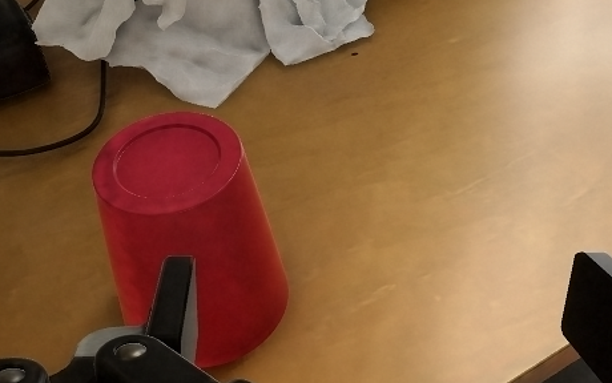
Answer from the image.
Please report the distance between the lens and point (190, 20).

17.5 inches.

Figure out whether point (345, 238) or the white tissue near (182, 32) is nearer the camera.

Point (345, 238).

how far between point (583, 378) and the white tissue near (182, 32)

14.9 inches.

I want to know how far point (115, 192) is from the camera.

9.4 inches.

